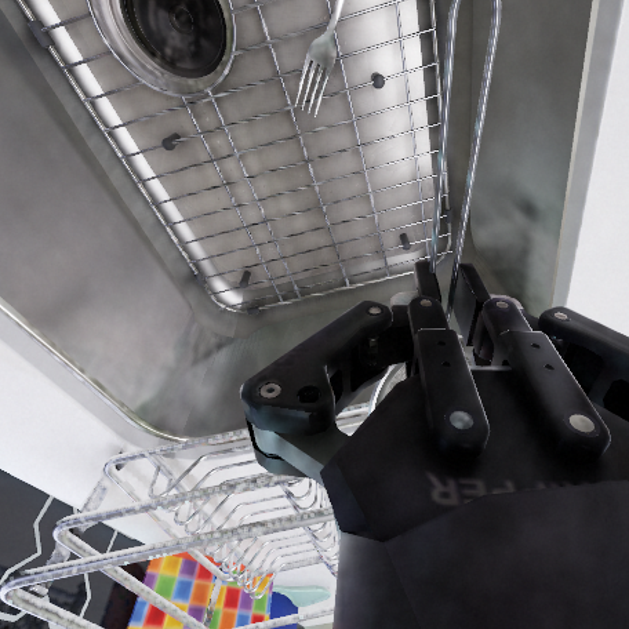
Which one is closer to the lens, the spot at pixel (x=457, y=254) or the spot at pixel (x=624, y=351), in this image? spot at pixel (x=624, y=351)
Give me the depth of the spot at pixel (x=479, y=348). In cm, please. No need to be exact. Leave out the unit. 12
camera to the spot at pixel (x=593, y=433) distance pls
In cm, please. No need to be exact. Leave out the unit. 6
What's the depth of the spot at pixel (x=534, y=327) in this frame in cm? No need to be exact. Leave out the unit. 11
